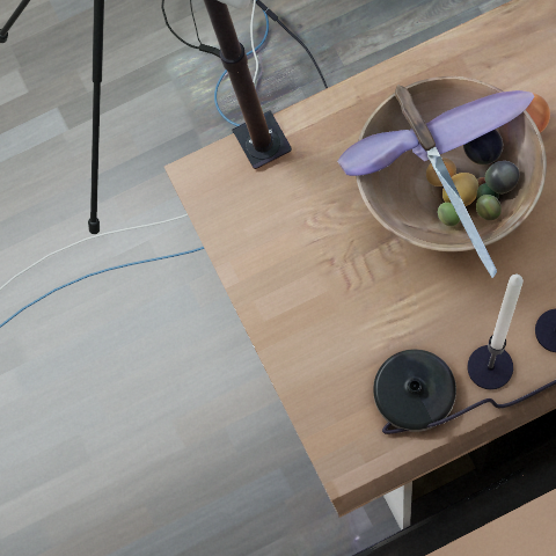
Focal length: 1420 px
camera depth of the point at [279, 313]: 8 feet.
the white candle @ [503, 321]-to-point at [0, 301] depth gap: 5 feet.
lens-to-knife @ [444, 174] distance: 8 feet.
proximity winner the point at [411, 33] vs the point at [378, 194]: The point at [378, 194].
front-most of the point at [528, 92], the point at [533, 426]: The point at [528, 92].
